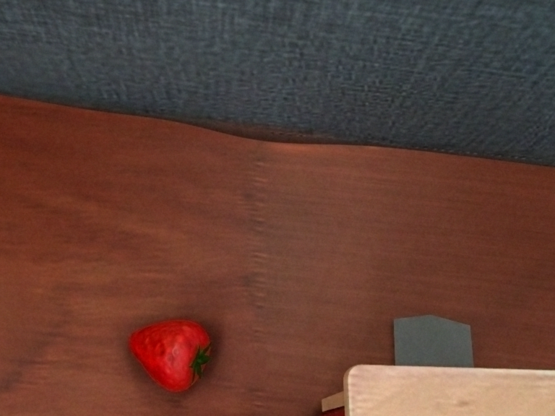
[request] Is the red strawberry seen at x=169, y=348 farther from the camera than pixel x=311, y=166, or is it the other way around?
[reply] pixel x=311, y=166
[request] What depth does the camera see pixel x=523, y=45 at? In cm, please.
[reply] 31.6
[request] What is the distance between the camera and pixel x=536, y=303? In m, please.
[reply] 0.386
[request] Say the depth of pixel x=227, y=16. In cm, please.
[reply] 31.0
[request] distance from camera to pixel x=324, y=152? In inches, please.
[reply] 16.2
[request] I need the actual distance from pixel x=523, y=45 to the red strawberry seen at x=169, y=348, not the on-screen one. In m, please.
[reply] 0.258
